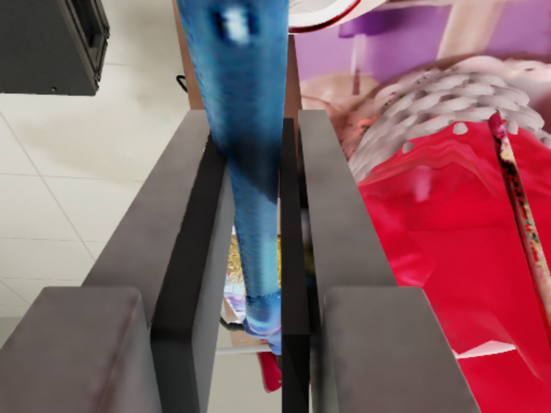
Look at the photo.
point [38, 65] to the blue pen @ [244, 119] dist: 76 cm
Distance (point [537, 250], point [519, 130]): 7 cm
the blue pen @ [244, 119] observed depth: 5 cm
